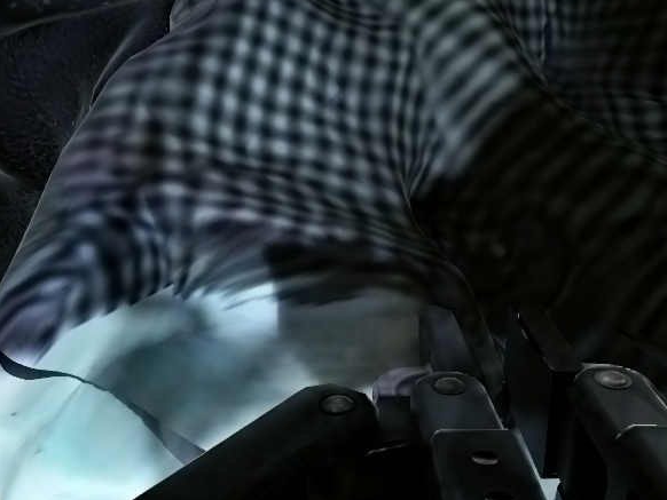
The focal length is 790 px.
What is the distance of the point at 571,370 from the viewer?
0.439 feet

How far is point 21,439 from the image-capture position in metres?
0.180

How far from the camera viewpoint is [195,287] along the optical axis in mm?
192

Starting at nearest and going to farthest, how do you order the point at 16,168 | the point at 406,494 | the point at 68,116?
the point at 406,494
the point at 68,116
the point at 16,168

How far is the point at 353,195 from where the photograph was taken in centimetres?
19.0

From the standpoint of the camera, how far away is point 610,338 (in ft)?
0.649

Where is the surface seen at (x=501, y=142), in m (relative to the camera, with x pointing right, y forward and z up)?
(0.045, 0.212, 0.029)

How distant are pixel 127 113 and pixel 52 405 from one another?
0.223 feet

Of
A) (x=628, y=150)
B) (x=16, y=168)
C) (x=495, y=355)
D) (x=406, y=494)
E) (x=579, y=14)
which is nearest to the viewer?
(x=406, y=494)

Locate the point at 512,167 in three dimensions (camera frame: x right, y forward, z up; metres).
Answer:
(0.048, 0.211, 0.022)

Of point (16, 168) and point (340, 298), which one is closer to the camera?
point (340, 298)

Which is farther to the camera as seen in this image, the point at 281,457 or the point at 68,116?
the point at 68,116

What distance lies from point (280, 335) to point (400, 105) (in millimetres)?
70

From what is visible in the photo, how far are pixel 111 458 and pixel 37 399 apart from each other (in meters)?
0.021

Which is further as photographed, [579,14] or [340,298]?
[579,14]

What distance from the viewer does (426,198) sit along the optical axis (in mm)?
221

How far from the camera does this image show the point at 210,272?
7.38 inches

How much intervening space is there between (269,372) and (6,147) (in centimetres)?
17.1

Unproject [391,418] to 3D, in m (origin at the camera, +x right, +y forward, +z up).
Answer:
(0.009, 0.126, -0.027)

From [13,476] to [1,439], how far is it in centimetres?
1.1

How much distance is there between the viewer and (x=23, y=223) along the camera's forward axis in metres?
0.345

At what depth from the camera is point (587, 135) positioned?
0.199 m

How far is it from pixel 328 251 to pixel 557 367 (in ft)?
0.197
